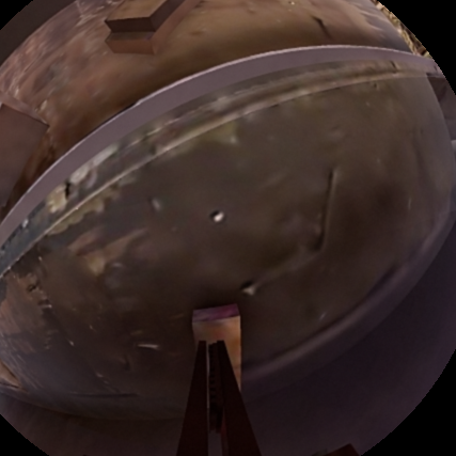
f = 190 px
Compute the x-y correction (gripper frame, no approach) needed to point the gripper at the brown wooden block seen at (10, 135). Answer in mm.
left 182 millimetres, up 151 millimetres

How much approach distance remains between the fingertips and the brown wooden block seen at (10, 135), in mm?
~6 millimetres

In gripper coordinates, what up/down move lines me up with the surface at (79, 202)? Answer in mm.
up 92 millimetres

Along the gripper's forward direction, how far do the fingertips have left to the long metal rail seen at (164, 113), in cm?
~4.4 centimetres

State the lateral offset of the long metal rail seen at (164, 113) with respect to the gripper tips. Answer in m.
left 0.036 metres

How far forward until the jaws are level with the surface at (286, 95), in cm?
~4.0 centimetres

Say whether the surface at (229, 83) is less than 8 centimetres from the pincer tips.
no

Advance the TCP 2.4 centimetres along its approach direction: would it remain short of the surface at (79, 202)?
yes

